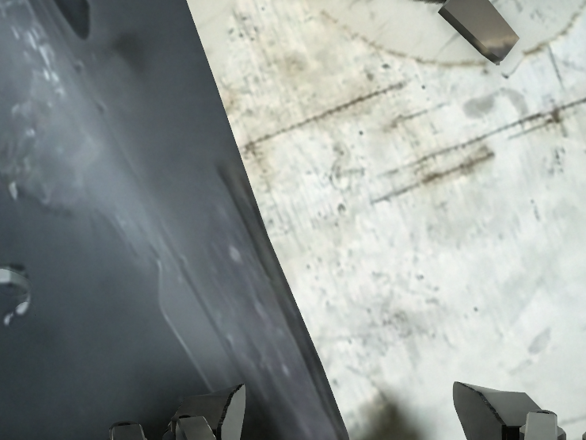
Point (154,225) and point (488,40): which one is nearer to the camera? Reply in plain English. Of point (154,225) and point (488,40), the lower depth value goes to point (154,225).
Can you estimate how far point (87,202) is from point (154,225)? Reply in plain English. Point (87,202) lies at a distance from point (154,225) of about 24 mm.
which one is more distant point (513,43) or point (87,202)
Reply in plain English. Of point (513,43) and point (87,202), the more distant from the viewpoint is point (513,43).
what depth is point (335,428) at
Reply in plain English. The camera is separated from point (335,428) by 289 mm.
